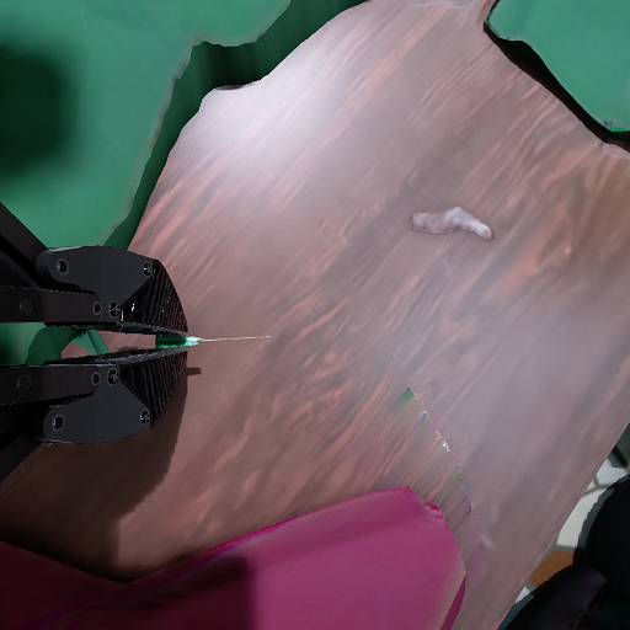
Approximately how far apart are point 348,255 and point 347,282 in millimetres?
17

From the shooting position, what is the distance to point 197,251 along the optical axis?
23.0cm

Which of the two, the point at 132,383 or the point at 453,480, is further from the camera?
the point at 453,480

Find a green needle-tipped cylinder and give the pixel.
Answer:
(176, 342)

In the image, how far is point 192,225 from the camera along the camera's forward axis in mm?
230

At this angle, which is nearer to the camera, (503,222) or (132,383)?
(132,383)

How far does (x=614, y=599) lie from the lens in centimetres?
92.9

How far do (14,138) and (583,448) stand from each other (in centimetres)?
39.1

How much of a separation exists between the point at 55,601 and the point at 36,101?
0.24 metres

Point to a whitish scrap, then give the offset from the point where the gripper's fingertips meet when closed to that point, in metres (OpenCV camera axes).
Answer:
[439, 222], offset (0.147, -0.073, 0.060)

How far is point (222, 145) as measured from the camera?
23.2 cm

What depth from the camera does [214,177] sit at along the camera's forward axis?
0.23m

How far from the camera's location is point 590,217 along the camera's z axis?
0.29 metres

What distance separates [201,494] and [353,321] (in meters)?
0.14

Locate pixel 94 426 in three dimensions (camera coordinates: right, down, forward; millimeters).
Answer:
(-64, 32, 119)

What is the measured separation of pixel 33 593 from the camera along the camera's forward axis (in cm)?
19.9

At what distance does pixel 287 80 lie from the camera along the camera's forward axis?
240 millimetres

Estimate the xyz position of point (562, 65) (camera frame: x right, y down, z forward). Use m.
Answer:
(0.167, -0.168, 0.274)
